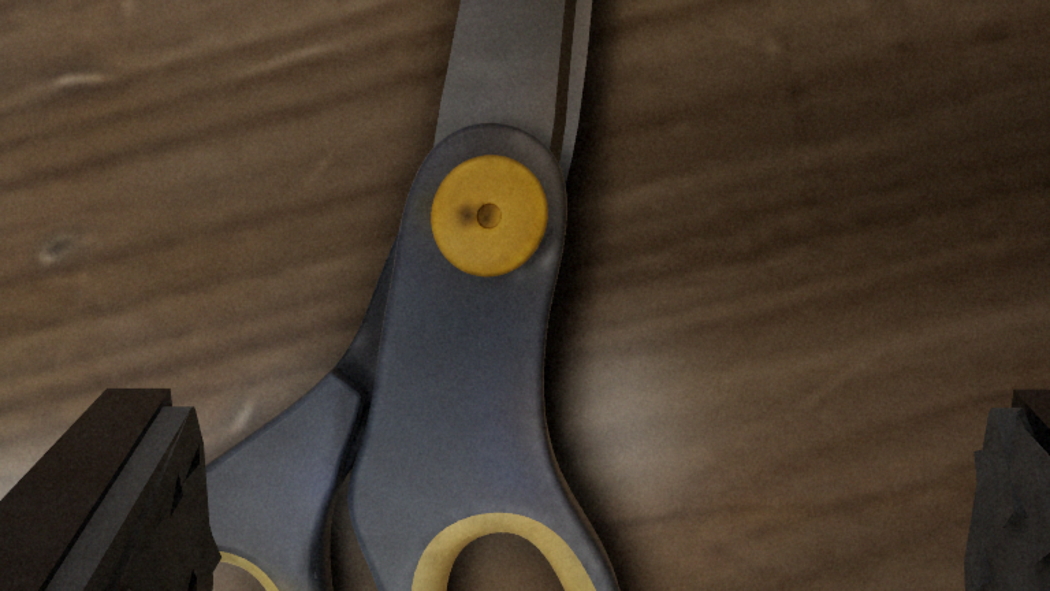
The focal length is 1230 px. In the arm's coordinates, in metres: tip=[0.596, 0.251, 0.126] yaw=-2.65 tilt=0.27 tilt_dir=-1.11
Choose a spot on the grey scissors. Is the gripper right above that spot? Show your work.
Grey scissors: pixel (461, 315)
Spot straight below the gripper: (551, 343)
Error right in the image ~ -0.012 m
Error up in the image ~ 0.004 m
Image right, in the arm's axes = (cos(yaw), sin(yaw)) = (cos(-2.65), sin(-2.65)) = (-0.882, -0.472)
Image up, in the arm's axes = (-sin(yaw), cos(yaw)) = (0.472, -0.882)
Move = error right * image right + error up * image up = -0.012 * (-0.882, -0.472) + 0.004 * (0.472, -0.882) = (0.012, 0.002) m
Goal = tip + move = (0.596, 0.251) + (0.012, 0.002) = (0.608, 0.253) m
Length of the move = sqrt(0.012**2 + 0.002**2) = 0.012 m
Lined up (within 0.02 m)? 0.012 < 0.02, so yes
